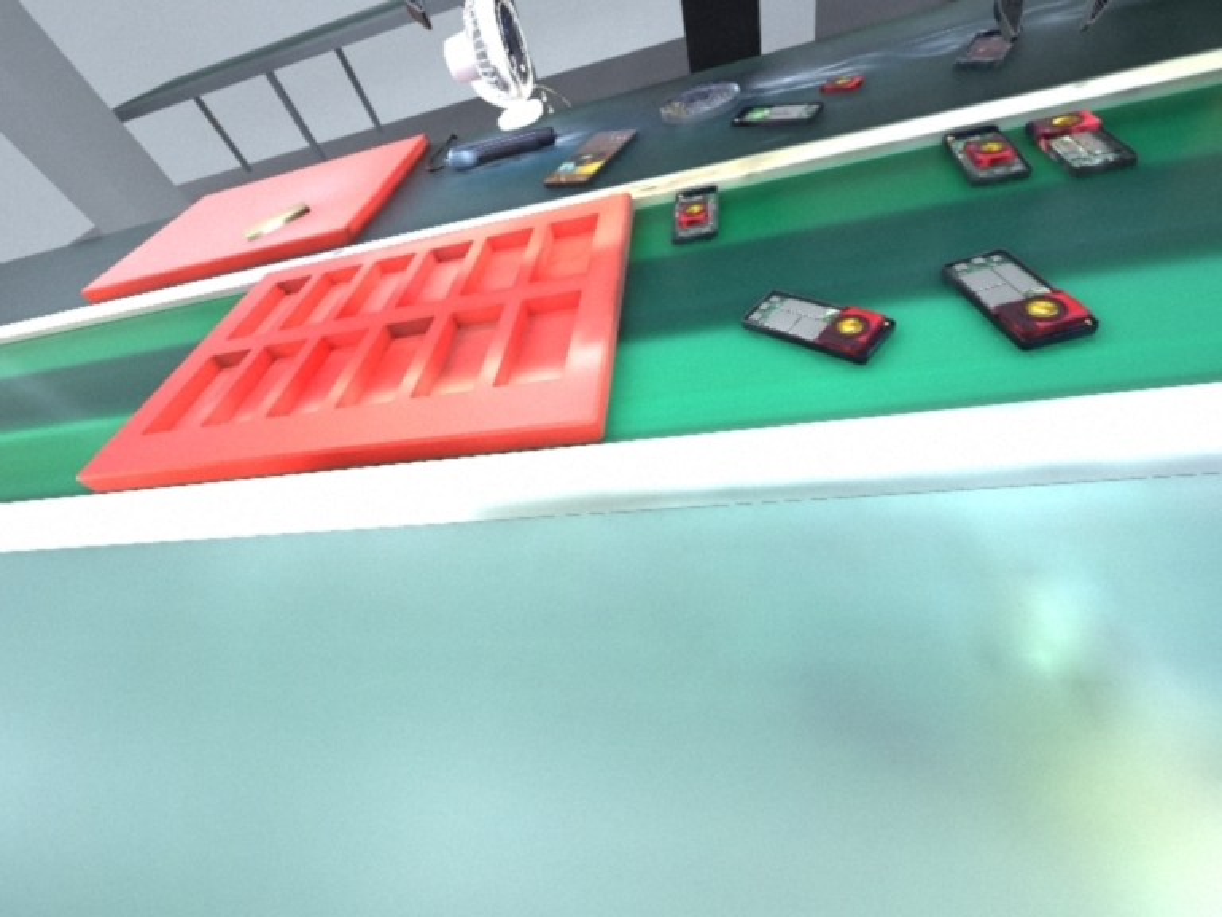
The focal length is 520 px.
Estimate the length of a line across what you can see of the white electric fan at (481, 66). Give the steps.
Physical size ~ 14.9 cm
Edges: (453, 74), (528, 55)
Size in pixels = sqrt((528 - 453)**2 + (74 - 55)**2) = 77 px
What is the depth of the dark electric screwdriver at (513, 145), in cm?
87.4
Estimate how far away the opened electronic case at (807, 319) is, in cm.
45.3
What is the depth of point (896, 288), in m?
0.440
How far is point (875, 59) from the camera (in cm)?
74.8
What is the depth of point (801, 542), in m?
0.305
